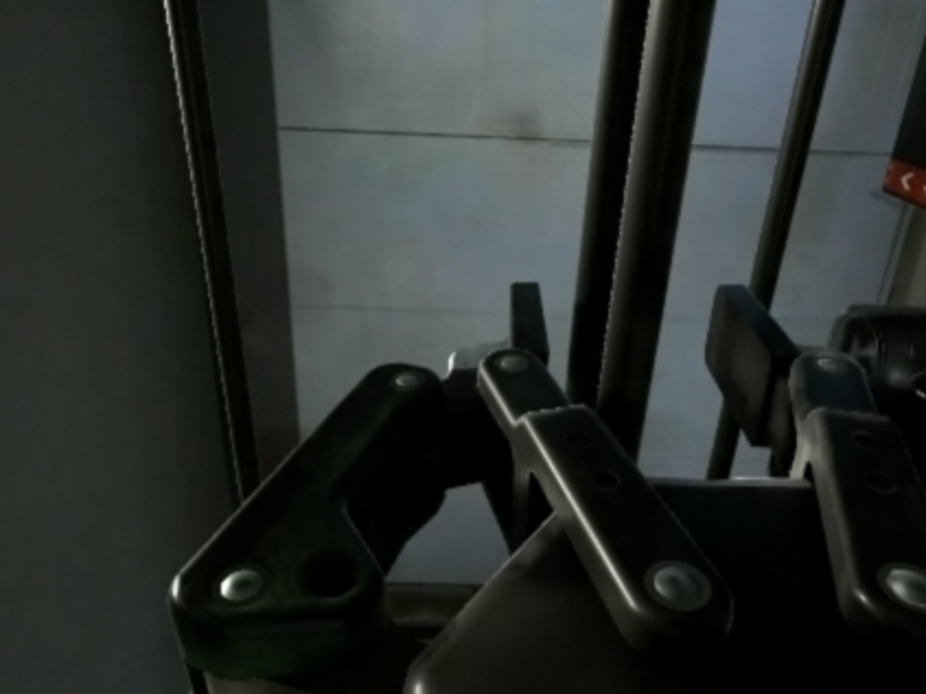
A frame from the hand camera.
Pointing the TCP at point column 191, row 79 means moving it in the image up.
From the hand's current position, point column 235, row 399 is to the left.
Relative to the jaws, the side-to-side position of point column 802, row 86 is 0.07 m to the right.
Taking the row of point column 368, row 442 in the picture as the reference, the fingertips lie above it.
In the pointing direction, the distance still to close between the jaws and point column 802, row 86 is 0.08 m.
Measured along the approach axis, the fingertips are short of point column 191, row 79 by 0.08 m.
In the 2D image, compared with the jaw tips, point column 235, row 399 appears lower.
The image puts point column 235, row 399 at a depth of 0.27 m.
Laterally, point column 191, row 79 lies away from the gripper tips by 0.13 m to the left.
